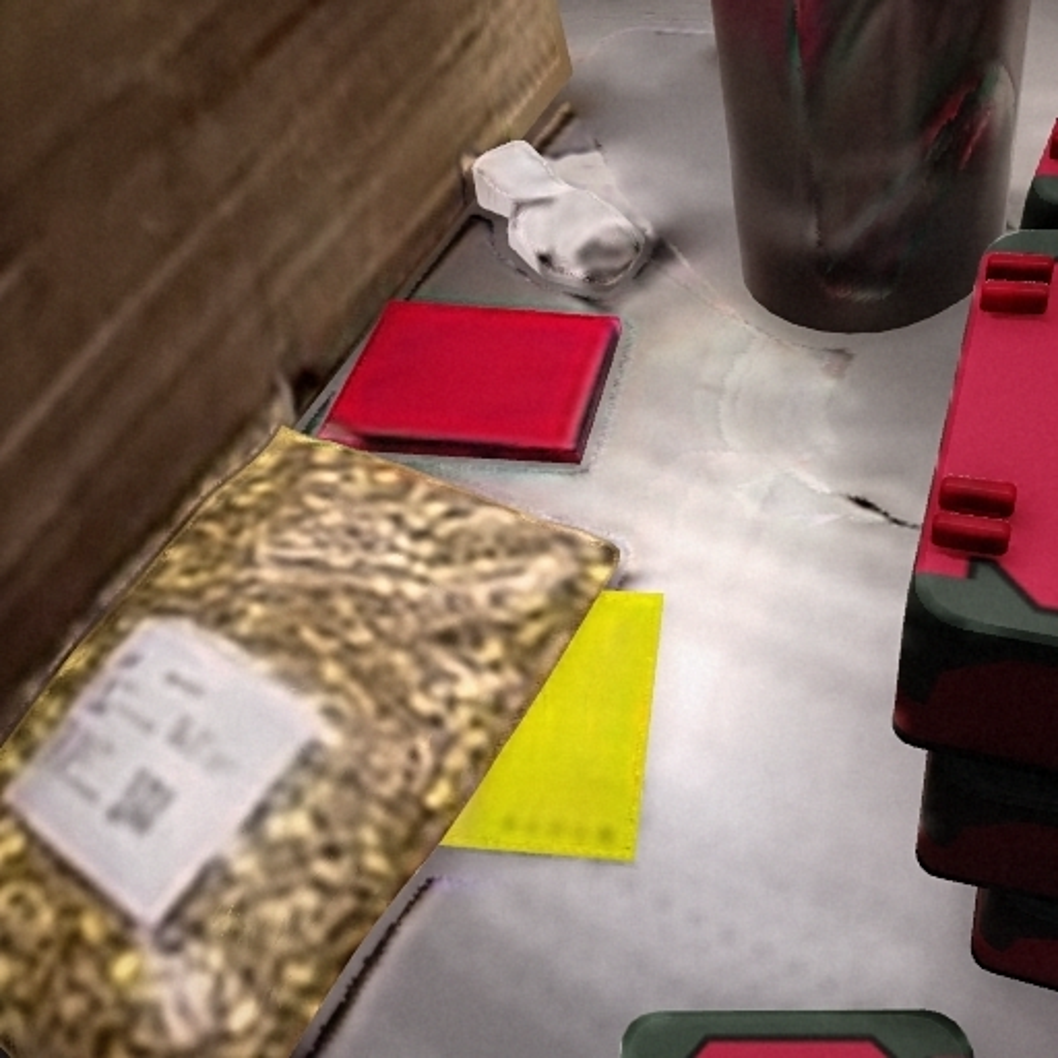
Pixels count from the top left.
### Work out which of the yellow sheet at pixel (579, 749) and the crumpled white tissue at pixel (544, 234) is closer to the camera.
The yellow sheet, it seems.

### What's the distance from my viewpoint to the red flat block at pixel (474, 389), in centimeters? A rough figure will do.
It's about 41 centimeters away.

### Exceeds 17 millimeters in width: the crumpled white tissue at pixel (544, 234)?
yes

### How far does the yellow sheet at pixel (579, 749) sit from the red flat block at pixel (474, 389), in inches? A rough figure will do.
That's roughly 6 inches.

